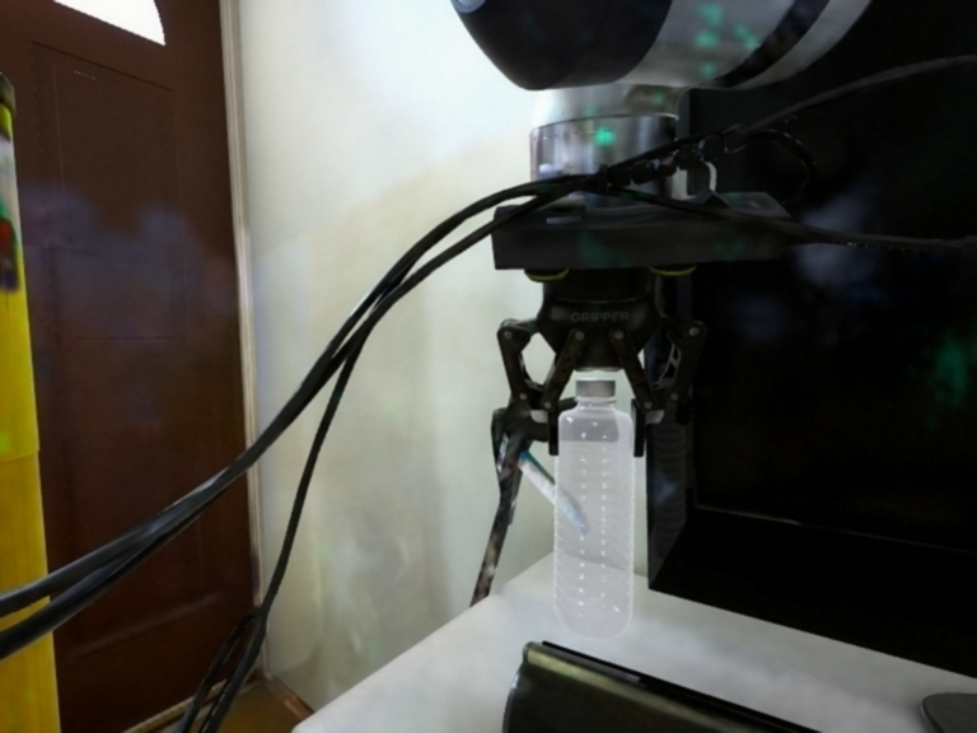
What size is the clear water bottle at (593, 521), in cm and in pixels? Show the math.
Physical size ≈ 17.4 cm
Edge pixels: (592, 638), (595, 398)
Size in pixels = √((595 - 592)² + (638 - 398)²) = 240 px
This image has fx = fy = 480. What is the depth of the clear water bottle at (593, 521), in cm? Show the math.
Distance = focal length · physical size / size in pixels = 480 · 17.4 / 240 = 34.8 cm
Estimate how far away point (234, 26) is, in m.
1.213
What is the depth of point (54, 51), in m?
0.985
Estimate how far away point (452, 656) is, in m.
0.417
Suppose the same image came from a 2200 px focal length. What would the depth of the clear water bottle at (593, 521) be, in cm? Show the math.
Distance = focal length · physical size / size in pixels = 2200 · 17.4 / 240 = 159.5 cm
